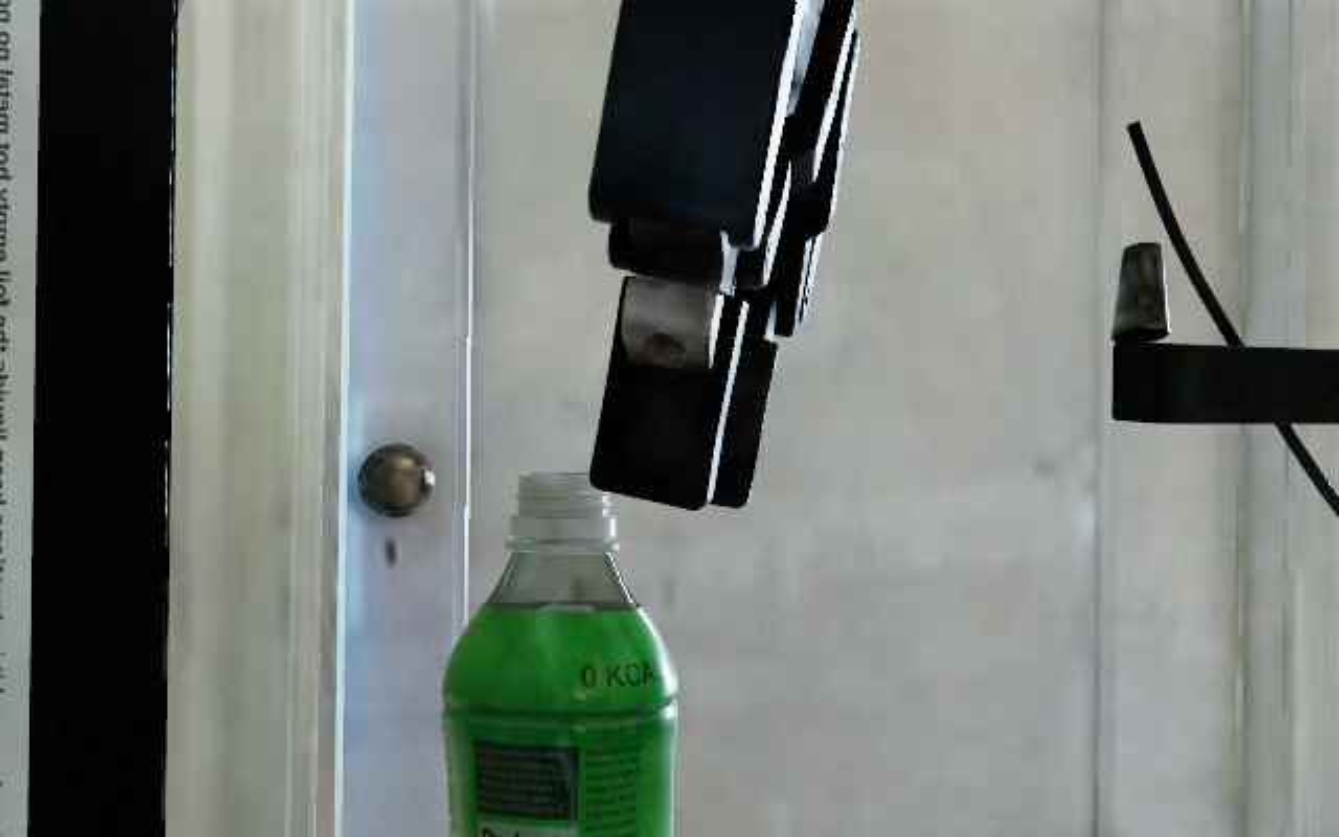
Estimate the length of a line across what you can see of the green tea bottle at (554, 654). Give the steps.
Real span ≈ 5.9 cm
Endpoints: (451, 654), (668, 654)
Span in the image = 668 − 451 = 217 px
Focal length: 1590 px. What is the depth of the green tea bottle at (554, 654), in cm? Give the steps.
Depth = focal length × real span / span in the image = 1590 × 5.9 / 217 = 43.2 cm
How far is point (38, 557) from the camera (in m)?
0.138
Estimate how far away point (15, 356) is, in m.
0.138
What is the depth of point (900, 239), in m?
1.300
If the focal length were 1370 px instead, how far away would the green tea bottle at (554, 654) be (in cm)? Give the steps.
Depth = focal length × real span / span in the image = 1370 × 5.9 / 217 = 37.2 cm
